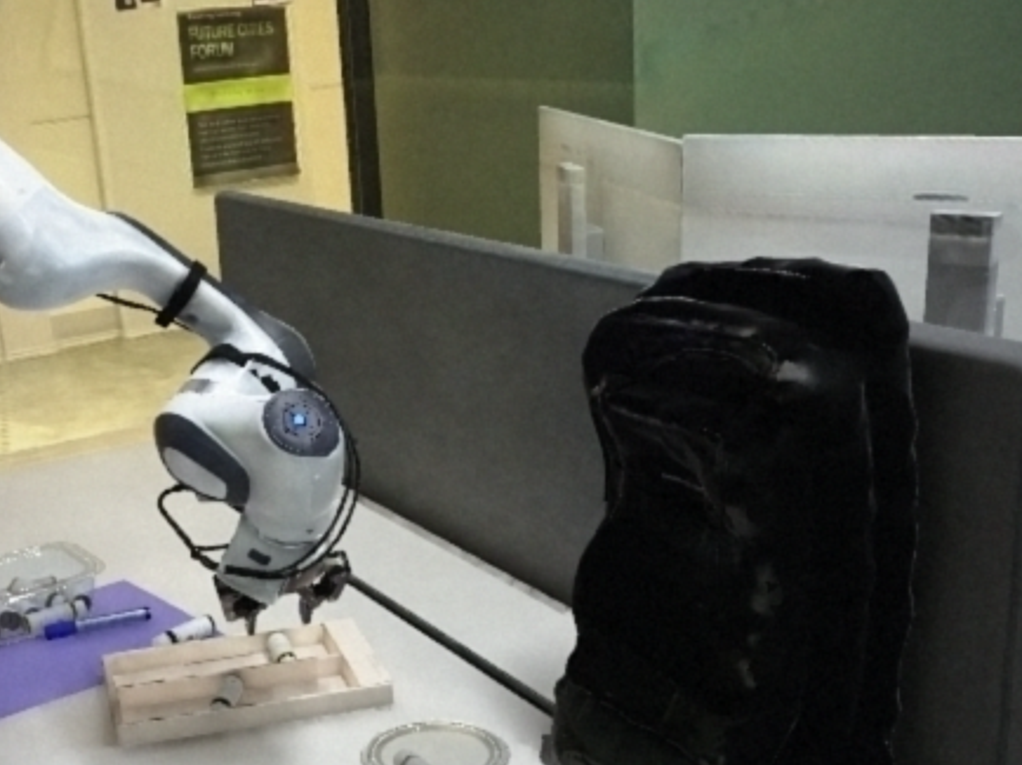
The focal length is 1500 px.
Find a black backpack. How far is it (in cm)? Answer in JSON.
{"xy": [698, 589], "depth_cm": 125.6}
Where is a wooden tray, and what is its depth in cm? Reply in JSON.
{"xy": [297, 686], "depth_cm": 160.8}
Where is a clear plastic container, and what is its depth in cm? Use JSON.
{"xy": [24, 589], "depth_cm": 175.6}
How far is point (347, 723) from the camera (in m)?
1.52
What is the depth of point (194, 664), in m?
1.68
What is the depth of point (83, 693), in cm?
164.0
